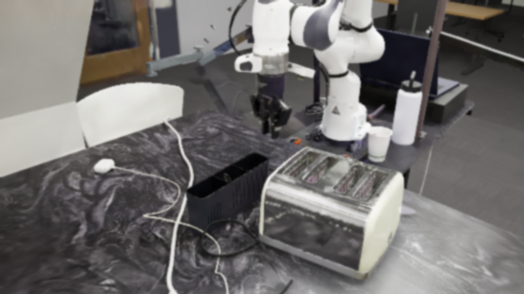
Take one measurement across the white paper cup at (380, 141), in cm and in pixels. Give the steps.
True span ≈ 13.2 cm
Edge pixels: (380, 126), (380, 161)
Apparent span = 161 − 126 = 35 px
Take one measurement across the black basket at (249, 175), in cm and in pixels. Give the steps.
True span ≈ 12.0 cm
Edge pixels: (216, 172), (239, 212)
Apparent span = √((239 − 216)² + (212 − 172)²) = 46 px
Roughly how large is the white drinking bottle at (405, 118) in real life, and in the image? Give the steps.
True span ≈ 28.2 cm
Edge pixels: (401, 144), (413, 72)
Apparent span = √((413 − 401)² + (144 − 72)²) = 73 px
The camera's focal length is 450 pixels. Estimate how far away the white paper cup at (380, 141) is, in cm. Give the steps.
Depth = focal length × true span ÷ apparent span = 450 × 13.2 ÷ 35 = 169.7 cm
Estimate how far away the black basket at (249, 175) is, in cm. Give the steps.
Depth = focal length × true span ÷ apparent span = 450 × 12.0 ÷ 46 = 117.4 cm
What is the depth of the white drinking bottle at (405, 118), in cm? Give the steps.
Depth = focal length × true span ÷ apparent span = 450 × 28.2 ÷ 73 = 173.8 cm
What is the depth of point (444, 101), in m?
1.972
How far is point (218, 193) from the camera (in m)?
1.066
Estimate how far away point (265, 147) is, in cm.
150.6
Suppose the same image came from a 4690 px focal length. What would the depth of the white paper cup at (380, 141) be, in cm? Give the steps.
Depth = focal length × true span ÷ apparent span = 4690 × 13.2 ÷ 35 = 1768.8 cm
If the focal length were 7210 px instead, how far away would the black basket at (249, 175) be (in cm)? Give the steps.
Depth = focal length × true span ÷ apparent span = 7210 × 12.0 ÷ 46 = 1880.9 cm
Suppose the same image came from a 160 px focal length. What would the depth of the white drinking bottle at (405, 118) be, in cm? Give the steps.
Depth = focal length × true span ÷ apparent span = 160 × 28.2 ÷ 73 = 61.8 cm
